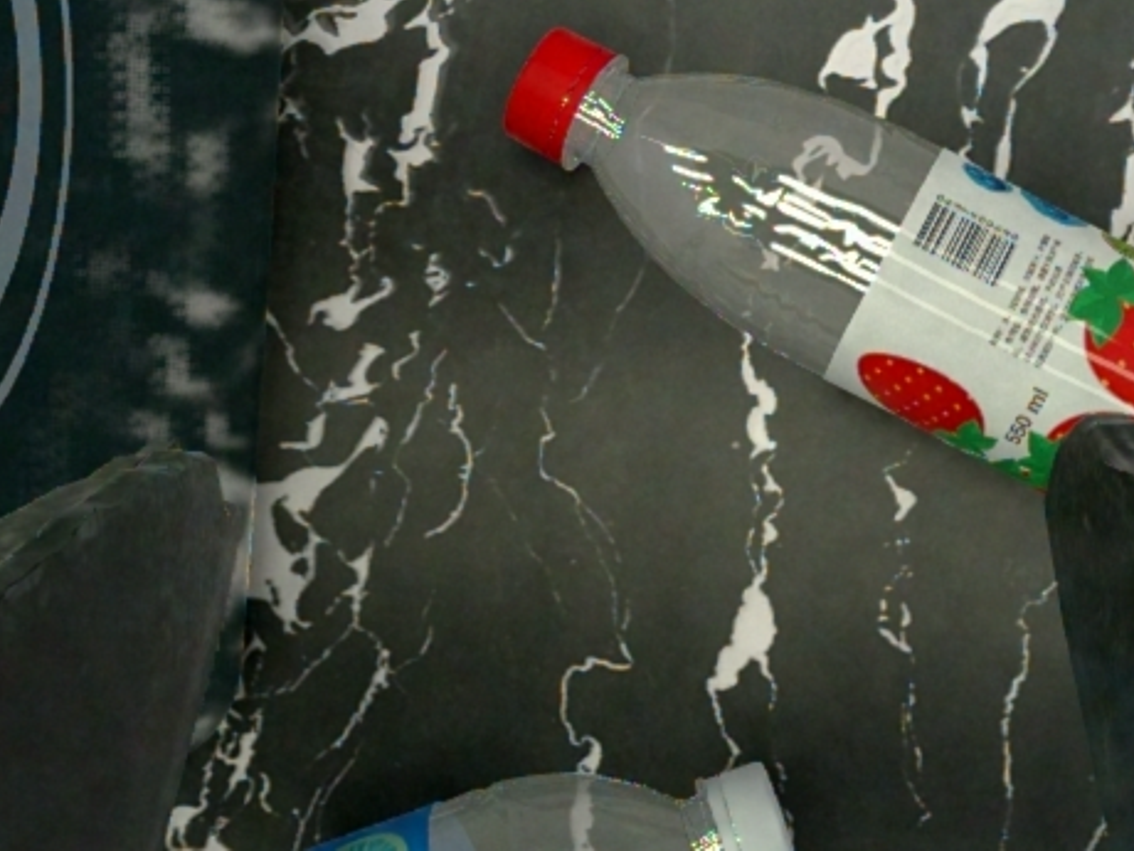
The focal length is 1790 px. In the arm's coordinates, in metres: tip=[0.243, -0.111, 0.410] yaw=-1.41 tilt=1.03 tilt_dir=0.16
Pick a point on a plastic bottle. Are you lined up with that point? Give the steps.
Plastic bottle: pixel (974, 275)
Spot straight below the gripper: (734, 495)
Error right in the image ≈ 0.058 m
Error up in the image ≈ 0.047 m
Image right, in the arm's axes = (cos(yaw), sin(yaw)) = (cos(-1.41), sin(-1.41)) = (0.160, -0.987)
Image up, in the arm's axes = (-sin(yaw), cos(yaw)) = (0.987, 0.160)
Move = error right · image right + error up · image up = 0.058 · (0.160, -0.987) + 0.047 · (0.987, 0.160) = (0.056, -0.050) m
Goal = tip + move = (0.243, -0.111) + (0.056, -0.050) = (0.299, -0.161) m
Length of the move = √(0.056² + (-0.050)²) = 0.075 m
Lined up (within 0.02 m)? 0.075 ≥ 0.02, so no
